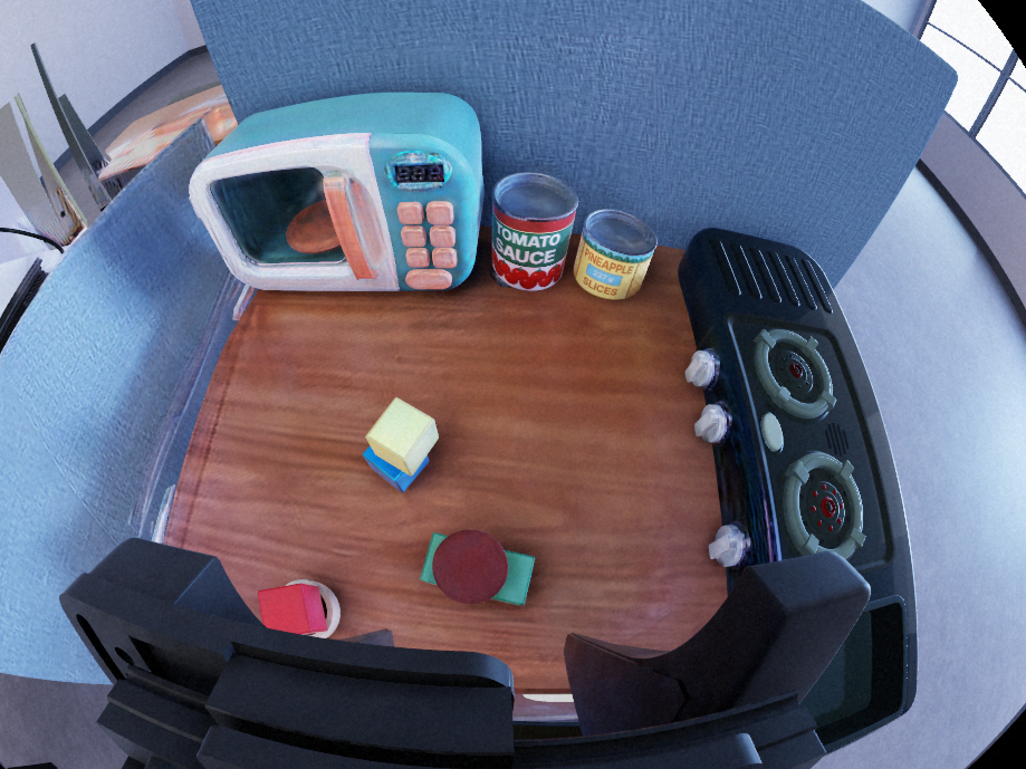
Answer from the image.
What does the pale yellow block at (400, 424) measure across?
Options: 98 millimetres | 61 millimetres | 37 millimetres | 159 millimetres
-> 37 millimetres
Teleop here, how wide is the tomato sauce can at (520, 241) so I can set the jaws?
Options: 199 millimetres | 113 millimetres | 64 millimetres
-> 64 millimetres
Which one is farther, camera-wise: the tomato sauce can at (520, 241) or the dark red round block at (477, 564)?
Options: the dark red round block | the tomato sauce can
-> the tomato sauce can
